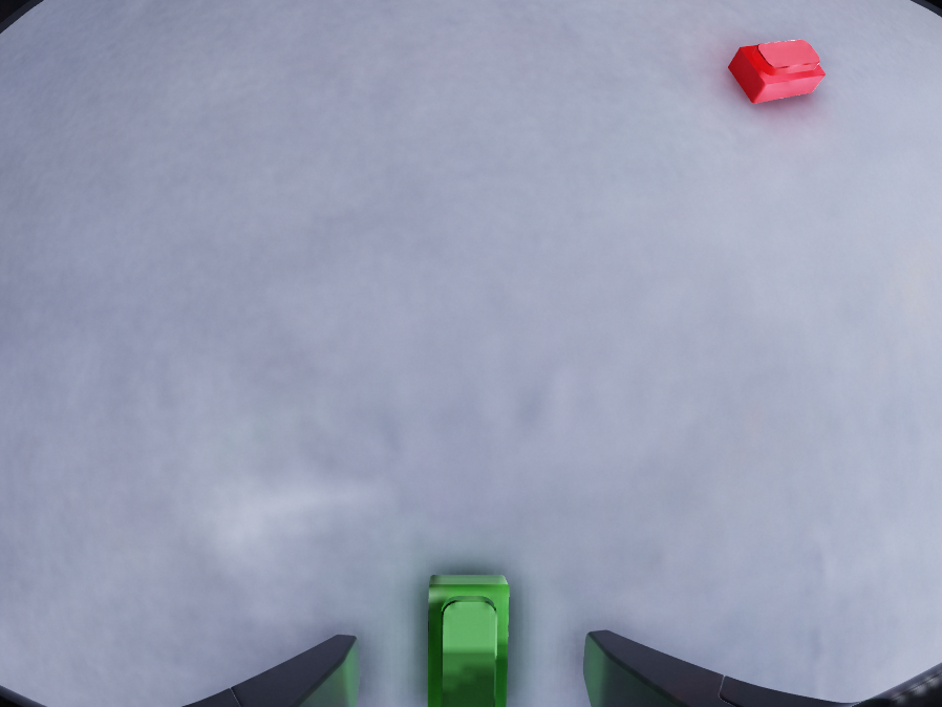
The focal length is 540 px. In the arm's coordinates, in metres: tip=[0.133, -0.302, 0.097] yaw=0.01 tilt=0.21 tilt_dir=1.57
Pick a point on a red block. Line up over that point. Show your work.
Red block: at (772, 59)
Where the gripper would land: (471, 657)
Gap right in the picture ≈ 0.097 m
Gap up in the picture ≈ 0.150 m
Picture right, in the arm's axes = (cos(yaw), sin(yaw)) = (cos(0.01), sin(0.01)) = (1.000, 0.010)
Picture up, in the arm's axes = (-sin(yaw), cos(yaw)) = (-0.010, 1.000)
Move = gap right · picture right + gap up · picture up = 0.097 · (1.000, 0.010) + 0.150 · (-0.010, 1.000) = (0.096, 0.151) m
New position = tip + move = (0.133, -0.302) + (0.096, 0.151) = (0.229, -0.151) m
Distance to move = √(0.096² + 0.151²) = 0.179 m
Lined up already (within 0.02 m)? 0.179 ≥ 0.02, so no
